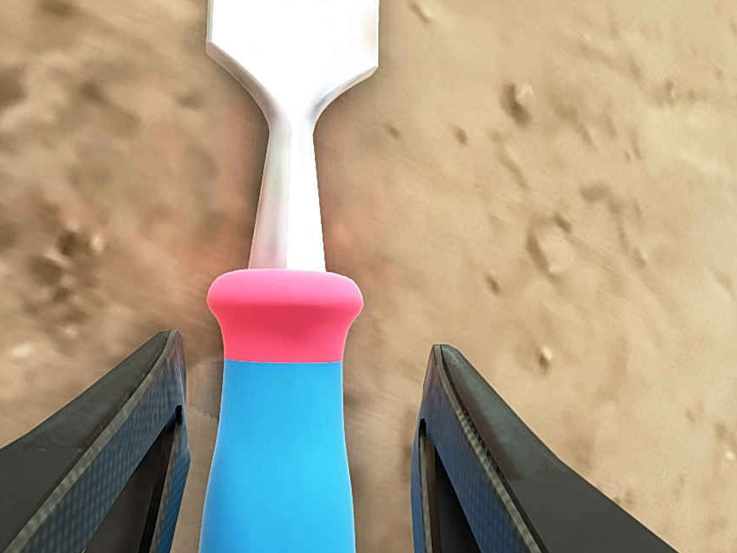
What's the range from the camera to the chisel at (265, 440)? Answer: 0.106 metres
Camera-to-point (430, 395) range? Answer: 0.094 metres
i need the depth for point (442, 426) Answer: 0.085 metres
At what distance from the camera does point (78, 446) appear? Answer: 0.064 metres
